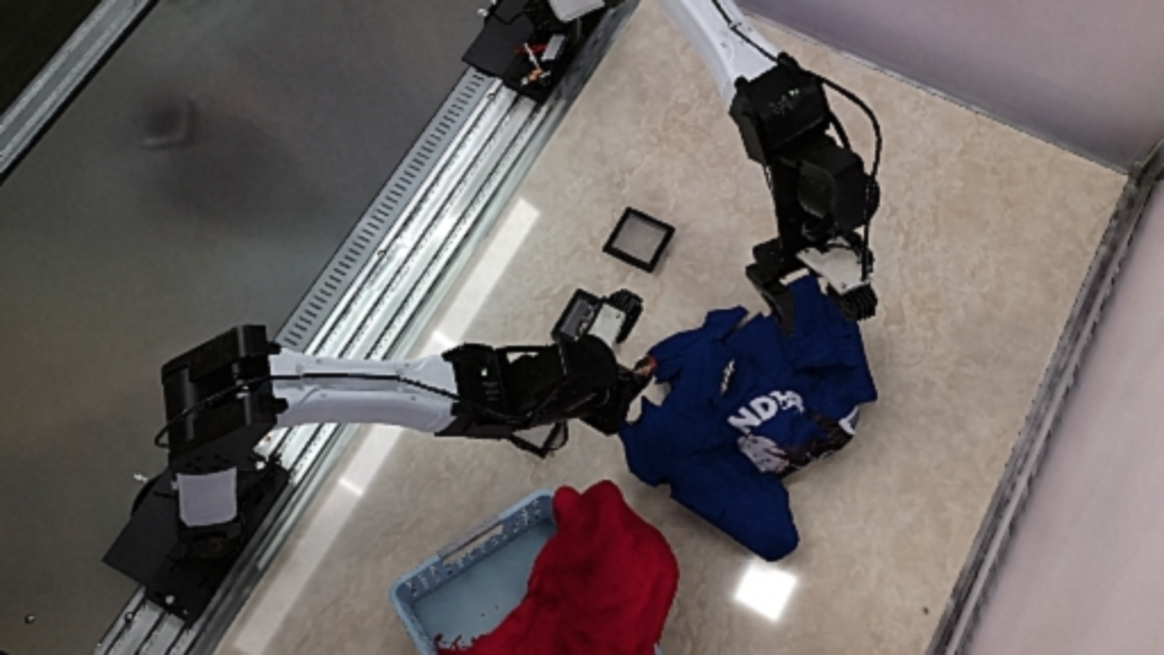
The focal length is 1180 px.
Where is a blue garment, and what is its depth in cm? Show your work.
Pixel: (815, 410)
Opposite edges: (654, 345), (843, 447)
Apparent size = sqrt((843 - 654)**2 + (447 - 345)**2) = 215 px
Actual size ~ 25.5 cm
Depth = focal length * actual size / apparent size = 1180 * 25.5 / 215 = 140.0 cm
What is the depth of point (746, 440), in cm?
136.5
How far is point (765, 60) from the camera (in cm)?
115.7
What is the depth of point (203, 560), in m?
1.344
